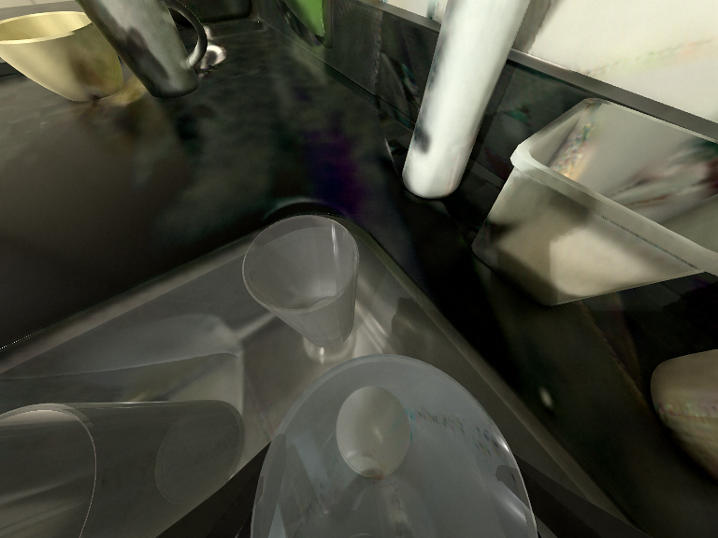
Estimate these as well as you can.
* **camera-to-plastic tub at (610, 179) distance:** 131 mm
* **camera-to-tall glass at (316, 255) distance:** 194 mm
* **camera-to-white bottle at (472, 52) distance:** 109 mm
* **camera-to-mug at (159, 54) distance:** 235 mm
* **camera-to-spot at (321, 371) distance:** 249 mm
